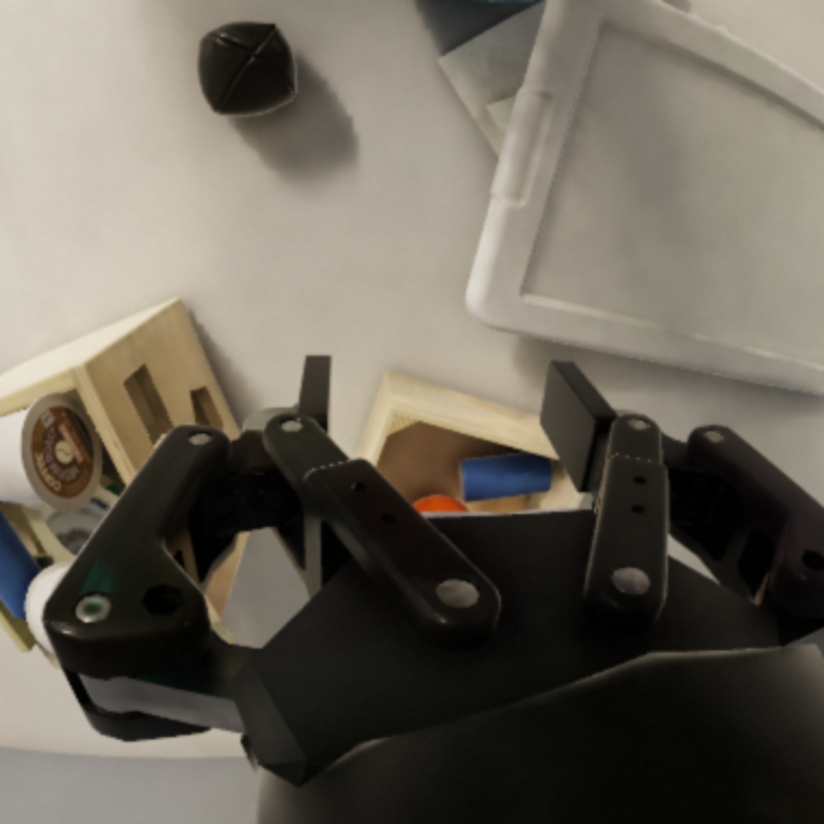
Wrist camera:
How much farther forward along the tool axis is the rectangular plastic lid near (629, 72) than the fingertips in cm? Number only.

13.7

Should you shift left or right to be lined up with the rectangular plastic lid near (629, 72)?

right

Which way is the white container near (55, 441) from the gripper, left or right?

left

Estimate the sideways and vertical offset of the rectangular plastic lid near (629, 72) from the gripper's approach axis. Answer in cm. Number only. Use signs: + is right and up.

(12.0, 10.9)

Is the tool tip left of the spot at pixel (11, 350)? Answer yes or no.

no

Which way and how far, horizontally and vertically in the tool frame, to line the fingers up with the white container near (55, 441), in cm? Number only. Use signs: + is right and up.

(-14.8, -4.2)

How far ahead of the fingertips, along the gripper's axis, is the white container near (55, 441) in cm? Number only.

3.7

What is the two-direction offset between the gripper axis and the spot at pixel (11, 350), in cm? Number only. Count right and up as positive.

(-26.7, -6.3)

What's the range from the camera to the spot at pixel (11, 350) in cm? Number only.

36.8

